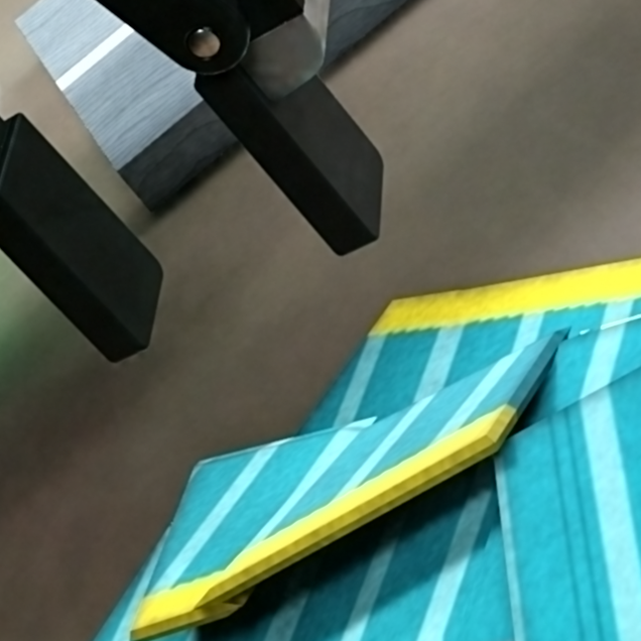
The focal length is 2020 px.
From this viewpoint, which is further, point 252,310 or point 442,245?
point 252,310

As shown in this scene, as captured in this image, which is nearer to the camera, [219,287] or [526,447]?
[526,447]

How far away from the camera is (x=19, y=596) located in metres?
0.565

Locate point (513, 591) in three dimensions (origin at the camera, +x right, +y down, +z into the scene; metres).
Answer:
(0.036, 0.051, 0.379)

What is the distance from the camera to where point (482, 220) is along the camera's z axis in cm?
56.3

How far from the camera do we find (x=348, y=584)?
43.8 cm

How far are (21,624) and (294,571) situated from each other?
0.411 ft

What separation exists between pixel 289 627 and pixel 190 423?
14.4cm

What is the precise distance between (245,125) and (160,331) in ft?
1.143

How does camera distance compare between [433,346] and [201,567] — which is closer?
[201,567]

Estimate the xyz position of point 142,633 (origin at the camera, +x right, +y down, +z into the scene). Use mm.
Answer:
(-39, 69, 443)

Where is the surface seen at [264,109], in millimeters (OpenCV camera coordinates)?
(-8, -30, 288)

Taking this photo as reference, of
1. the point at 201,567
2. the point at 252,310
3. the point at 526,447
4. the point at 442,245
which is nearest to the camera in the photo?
the point at 526,447

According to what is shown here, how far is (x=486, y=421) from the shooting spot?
409 millimetres

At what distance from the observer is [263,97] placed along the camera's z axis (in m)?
0.289

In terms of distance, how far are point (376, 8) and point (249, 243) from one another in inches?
4.41

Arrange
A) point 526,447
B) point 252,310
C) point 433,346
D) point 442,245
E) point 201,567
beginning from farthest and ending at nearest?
point 252,310 → point 442,245 → point 433,346 → point 201,567 → point 526,447

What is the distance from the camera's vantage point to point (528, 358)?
435 mm

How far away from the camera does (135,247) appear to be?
33.3 cm

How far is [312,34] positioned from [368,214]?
33 mm

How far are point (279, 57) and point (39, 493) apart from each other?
339 mm

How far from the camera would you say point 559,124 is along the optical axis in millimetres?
576

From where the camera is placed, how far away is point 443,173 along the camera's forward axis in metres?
0.597
